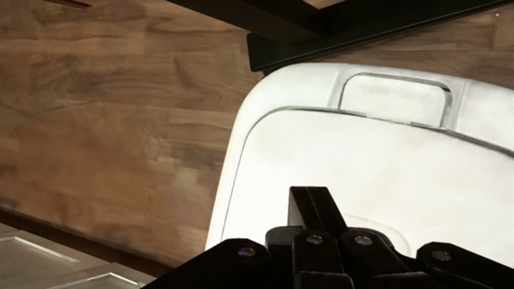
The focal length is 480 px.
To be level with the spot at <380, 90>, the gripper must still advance twenty-three centimetres.
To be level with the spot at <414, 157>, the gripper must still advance nineteen centimetres.
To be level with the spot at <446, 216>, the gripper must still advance fifteen centimetres.
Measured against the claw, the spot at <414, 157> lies right.
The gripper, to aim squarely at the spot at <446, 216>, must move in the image down.
